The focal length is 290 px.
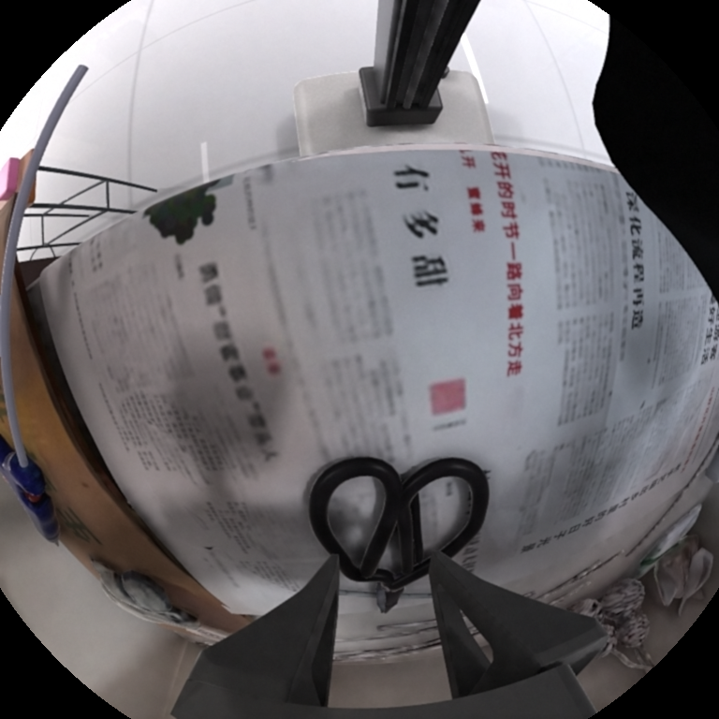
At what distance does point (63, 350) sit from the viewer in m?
0.10

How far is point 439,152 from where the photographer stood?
8.1 cm

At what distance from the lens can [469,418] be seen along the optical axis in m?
0.11

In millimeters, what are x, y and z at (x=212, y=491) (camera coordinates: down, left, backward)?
(66, 74, -125)

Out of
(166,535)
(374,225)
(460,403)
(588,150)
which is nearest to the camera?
(374,225)

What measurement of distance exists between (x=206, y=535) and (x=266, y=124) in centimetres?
97.4

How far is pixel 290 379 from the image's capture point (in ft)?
0.35

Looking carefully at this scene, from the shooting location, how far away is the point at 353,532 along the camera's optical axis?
0.14 metres

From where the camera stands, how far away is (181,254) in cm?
9.1

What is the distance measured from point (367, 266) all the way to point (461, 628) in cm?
13.2

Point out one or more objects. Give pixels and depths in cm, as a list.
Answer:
- black scissors (407, 518): 12.1 cm
- grey rag (130, 584): 13.6 cm

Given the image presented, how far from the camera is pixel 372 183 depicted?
86mm

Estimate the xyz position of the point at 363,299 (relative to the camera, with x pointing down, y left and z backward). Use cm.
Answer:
(-2.1, -0.1, -9.9)

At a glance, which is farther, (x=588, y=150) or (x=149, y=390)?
(x=588, y=150)

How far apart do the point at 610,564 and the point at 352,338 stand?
0.39 m

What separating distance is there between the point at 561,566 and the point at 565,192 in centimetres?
28.1

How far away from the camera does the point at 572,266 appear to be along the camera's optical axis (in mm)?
93

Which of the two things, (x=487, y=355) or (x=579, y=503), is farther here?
(x=579, y=503)
